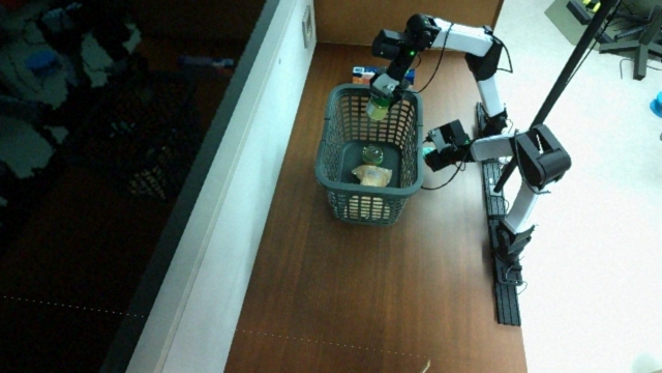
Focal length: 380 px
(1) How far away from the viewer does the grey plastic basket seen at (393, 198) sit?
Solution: 1037 millimeters
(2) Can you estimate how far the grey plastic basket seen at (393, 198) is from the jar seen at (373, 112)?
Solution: 309 millimeters
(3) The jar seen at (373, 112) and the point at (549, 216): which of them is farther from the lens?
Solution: The point at (549, 216)
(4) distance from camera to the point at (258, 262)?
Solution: 1222 millimeters
